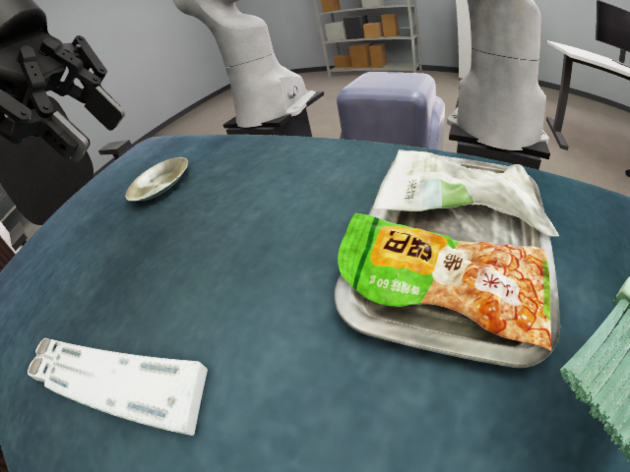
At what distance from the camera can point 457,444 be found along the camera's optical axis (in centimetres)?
13.9

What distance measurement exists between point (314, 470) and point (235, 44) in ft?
2.100

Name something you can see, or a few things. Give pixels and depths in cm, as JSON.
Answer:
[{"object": "silver plate", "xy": [153, 181], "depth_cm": 50.7}, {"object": "white printed package", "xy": [406, 181], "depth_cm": 29.4}, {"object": "white folded laptop stand", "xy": [153, 382], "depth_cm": 19.3}]

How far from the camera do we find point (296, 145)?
18.81 inches

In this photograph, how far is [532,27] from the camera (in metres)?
0.234

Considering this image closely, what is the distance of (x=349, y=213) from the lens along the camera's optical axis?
0.322 meters

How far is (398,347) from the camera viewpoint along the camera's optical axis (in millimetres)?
202

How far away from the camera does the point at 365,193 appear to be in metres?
0.344

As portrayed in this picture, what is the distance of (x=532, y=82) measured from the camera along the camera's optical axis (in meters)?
0.290

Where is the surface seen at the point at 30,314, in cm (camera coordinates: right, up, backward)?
(-47.7, -13.1, -30.3)

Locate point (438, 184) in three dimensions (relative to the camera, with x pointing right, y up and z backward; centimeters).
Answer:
(12.3, 5.2, -26.8)

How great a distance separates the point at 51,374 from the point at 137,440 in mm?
151

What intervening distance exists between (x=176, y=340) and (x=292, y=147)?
0.356 metres

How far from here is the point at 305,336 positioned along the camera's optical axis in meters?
0.224

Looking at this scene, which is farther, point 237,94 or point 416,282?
point 237,94

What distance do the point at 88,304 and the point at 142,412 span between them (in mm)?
212

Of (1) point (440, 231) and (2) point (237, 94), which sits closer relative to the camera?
(1) point (440, 231)

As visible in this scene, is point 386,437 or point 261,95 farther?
point 261,95
